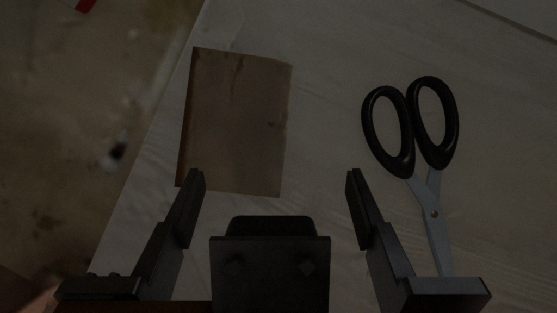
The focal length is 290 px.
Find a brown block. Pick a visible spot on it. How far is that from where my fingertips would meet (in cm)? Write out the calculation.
Where the fingertips would meet: at (275, 179), depth: about 16.6 cm
Brown block: at (229, 124), depth: about 19.1 cm
Forward = object depth - fingertip depth = 19.1 - 16.6 = 2.5 cm
Right of the fingertips: about -3.0 cm
Down from the fingertips: about -3.4 cm
Straight-line distance = sqrt(forward^2 + right^2 + down^2) = sqrt(2.5^2 + (-3.0)^2 + (-3.4)^2) = 5.2 cm
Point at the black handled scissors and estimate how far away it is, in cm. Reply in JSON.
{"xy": [433, 225], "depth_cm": 22.4}
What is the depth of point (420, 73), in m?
0.23
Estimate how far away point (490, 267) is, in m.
0.23
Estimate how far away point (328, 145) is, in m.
0.23
